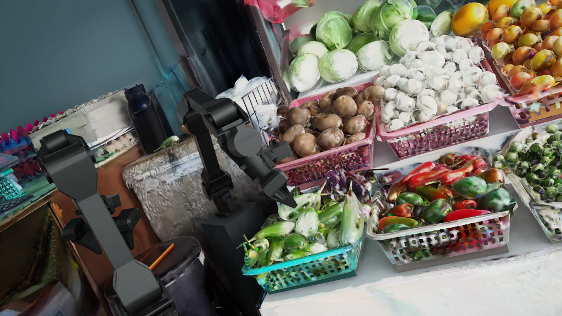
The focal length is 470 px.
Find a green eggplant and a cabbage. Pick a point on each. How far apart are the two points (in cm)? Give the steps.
Green eggplant: at (284, 209), depth ~ 103.3 cm
Cabbage: at (303, 77), depth ~ 166.3 cm
Offset in the image plane ~ 40.6 cm
Depth offset = 166.3 - 103.3 = 63.0 cm
Straight-line distance = sqrt(offset in the image plane**2 + depth offset**2) = sqrt(40.6**2 + 63.0**2) = 74.9 cm
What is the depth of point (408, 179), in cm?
107.0
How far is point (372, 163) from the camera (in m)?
1.285
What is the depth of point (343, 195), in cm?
110.3
